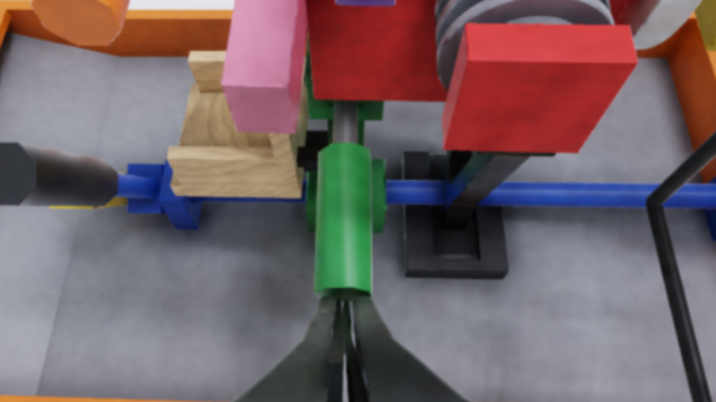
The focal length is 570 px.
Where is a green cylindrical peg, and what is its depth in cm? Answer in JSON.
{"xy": [333, 276], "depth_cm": 13.7}
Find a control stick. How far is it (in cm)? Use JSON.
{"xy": [65, 174], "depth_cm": 14.7}
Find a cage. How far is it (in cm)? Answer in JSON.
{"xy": [693, 163], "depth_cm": 12.3}
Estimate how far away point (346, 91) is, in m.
0.146
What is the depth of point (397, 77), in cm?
14.0
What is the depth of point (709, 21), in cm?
11.6
